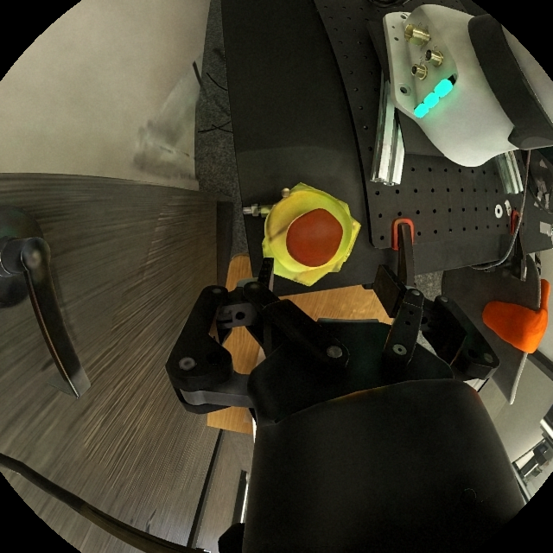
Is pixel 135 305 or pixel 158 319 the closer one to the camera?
pixel 135 305

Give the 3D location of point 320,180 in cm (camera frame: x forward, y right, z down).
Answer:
(24.1, 4.9, -10.7)

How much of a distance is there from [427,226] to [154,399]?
542 millimetres

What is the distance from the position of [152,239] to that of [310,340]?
402mm

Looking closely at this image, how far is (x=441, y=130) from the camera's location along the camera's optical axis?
0.16m

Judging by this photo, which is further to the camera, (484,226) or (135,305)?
(135,305)

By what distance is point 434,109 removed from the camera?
0.14m

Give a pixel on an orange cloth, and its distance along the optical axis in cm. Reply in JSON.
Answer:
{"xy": [522, 321], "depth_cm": 24.7}

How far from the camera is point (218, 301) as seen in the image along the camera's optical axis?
0.10 m

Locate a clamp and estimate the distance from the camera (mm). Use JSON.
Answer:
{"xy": [514, 266], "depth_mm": 222}

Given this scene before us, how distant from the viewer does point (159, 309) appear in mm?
424

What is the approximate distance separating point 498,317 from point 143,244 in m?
0.73

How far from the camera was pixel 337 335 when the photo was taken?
91mm

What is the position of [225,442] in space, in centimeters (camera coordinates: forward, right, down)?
(130.5, -35.7, 115.5)

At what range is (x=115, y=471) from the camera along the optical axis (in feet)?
0.69

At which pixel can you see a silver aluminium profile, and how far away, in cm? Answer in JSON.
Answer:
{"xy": [394, 147], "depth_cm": 19.7}

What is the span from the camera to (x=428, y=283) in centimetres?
105.8

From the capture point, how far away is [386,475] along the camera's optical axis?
2.5cm

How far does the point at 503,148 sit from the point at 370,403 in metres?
0.25

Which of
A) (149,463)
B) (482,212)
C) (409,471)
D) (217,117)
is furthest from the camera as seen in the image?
(217,117)
